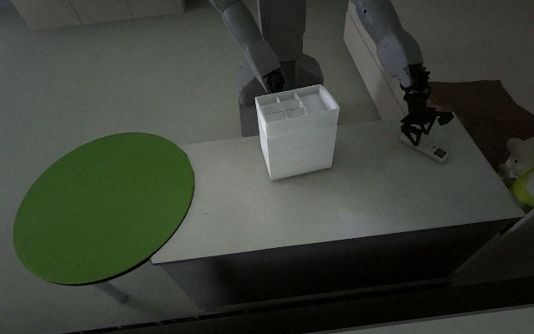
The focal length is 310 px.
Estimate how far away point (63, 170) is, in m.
1.162
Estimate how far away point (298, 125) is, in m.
0.894
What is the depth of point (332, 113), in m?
0.886
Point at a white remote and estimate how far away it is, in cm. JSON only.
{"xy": [430, 148], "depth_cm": 108.9}
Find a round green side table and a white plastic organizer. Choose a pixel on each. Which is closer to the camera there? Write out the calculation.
Round green side table: pixel (73, 217), depth ≈ 103.3 cm
White plastic organizer: pixel (309, 127), depth ≈ 91.0 cm
Comparison: 91.0 < 103.3
Closer to the camera: white plastic organizer
